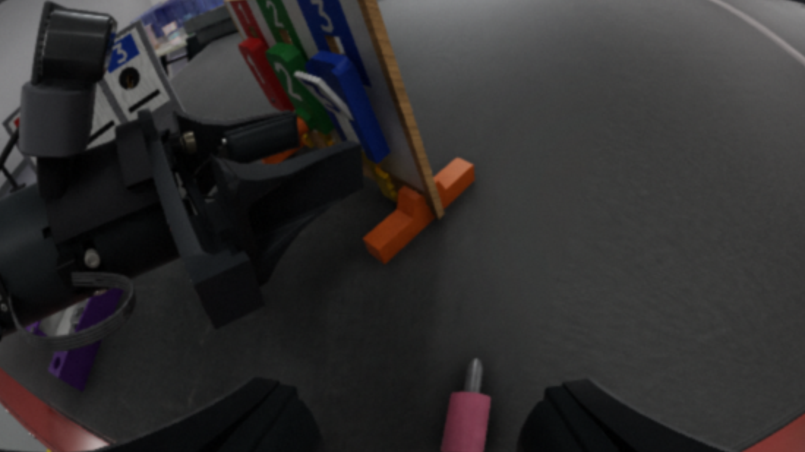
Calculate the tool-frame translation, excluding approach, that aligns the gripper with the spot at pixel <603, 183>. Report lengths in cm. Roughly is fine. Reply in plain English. To center the spot at pixel <603, 183> on the tool axis, the gripper moves 14 centimetres to the right and 6 centimetres up.
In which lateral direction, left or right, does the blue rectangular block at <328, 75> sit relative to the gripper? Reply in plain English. For alignment with the blue rectangular block at <328, 75>, the direction of travel is left.
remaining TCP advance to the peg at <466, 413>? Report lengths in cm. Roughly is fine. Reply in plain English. Only counting the approach direction, the peg at <466, 413> is forward of the fingertip plane by 8 centimetres.
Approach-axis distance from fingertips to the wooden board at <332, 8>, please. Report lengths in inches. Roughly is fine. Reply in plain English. Counting only the direction the gripper points, the wooden board at <332, 8> is ahead of the jaw tips by 3 inches.
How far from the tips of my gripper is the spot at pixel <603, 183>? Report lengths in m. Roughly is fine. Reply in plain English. Distance from the claw tips to the spot at pixel <603, 183> is estimated at 0.24 metres.
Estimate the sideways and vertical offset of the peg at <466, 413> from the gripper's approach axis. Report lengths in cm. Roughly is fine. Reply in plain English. Aligning the claw with the peg at <466, 413> in the gripper's own frame takes 2 centimetres to the right and 5 centimetres down.
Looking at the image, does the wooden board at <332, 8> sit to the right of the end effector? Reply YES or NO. NO
